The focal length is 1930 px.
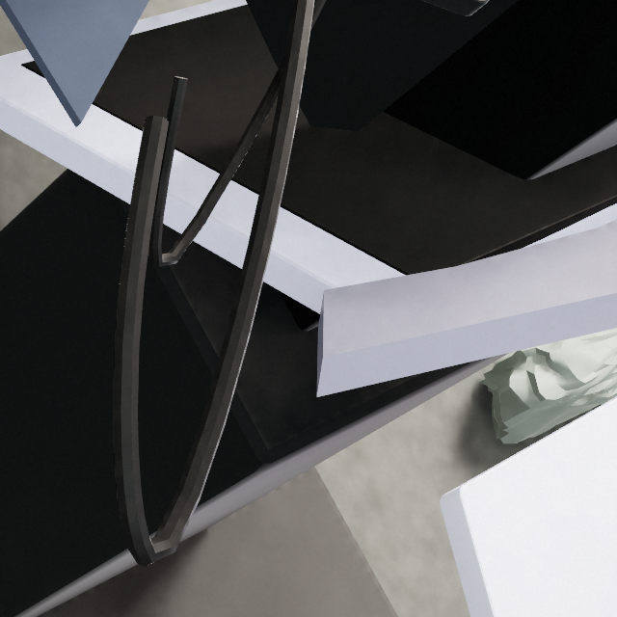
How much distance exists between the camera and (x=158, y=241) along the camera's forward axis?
55.1 centimetres

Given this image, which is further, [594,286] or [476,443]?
[476,443]

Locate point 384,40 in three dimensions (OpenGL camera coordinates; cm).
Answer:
(3.0, 10.5, -75.4)

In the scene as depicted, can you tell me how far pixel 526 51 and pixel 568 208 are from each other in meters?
0.065

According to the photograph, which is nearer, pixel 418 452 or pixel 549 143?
pixel 549 143

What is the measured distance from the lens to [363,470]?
1549 mm

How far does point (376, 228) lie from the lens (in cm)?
73.2

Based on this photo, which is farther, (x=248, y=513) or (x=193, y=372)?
(x=248, y=513)

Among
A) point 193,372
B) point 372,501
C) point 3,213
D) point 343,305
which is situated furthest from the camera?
point 372,501

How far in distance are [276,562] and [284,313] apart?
1.407 feet

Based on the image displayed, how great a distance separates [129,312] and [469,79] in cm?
31.7

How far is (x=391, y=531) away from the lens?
60.67 inches

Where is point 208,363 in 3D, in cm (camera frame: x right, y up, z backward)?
(-4.5, -2.5, -86.7)

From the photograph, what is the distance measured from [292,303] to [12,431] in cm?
17.9

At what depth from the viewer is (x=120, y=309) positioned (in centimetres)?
51.0

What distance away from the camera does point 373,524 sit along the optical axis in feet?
5.029

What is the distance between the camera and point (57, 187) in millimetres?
900

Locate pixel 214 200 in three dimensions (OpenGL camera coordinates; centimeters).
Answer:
(-2.8, 3.2, -57.2)

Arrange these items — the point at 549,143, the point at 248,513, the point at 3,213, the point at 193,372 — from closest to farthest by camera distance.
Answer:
the point at 549,143 → the point at 193,372 → the point at 248,513 → the point at 3,213

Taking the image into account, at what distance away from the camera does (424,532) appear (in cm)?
156.1

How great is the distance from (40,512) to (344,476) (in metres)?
0.572

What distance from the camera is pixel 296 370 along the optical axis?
892mm

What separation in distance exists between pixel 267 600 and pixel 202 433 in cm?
75.9
